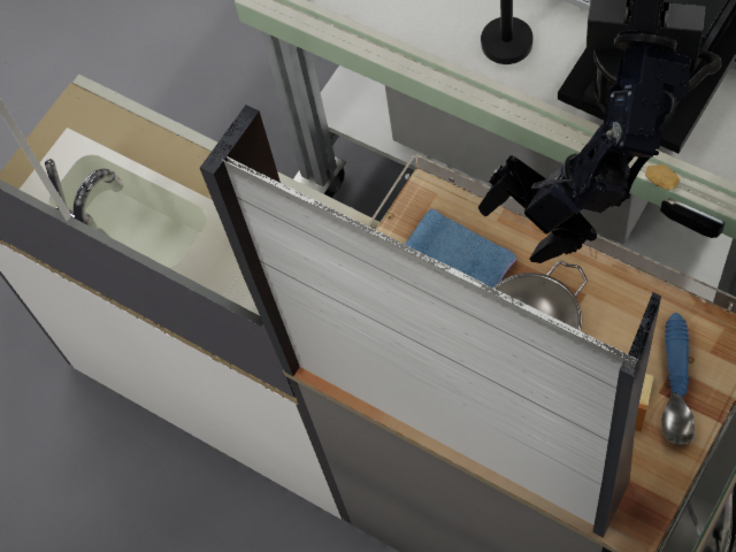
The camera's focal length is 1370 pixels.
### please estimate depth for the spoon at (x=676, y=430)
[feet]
4

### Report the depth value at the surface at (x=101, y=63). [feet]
7

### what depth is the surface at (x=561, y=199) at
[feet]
4

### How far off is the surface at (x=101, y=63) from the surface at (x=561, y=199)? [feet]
4

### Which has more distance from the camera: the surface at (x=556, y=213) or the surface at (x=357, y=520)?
surface at (x=357, y=520)

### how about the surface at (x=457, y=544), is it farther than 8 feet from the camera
no

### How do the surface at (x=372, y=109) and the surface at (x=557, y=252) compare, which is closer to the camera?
surface at (x=557, y=252)

